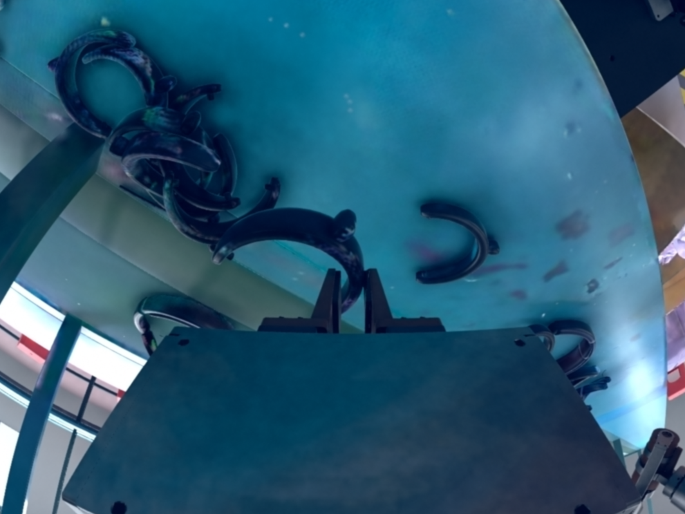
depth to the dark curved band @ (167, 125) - 19 centimeters
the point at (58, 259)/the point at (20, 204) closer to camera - the point at (20, 204)
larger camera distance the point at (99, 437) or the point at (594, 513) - the point at (99, 437)
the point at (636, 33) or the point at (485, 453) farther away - the point at (636, 33)
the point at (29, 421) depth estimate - 33 centimeters
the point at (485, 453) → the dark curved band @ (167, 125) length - 23 centimeters
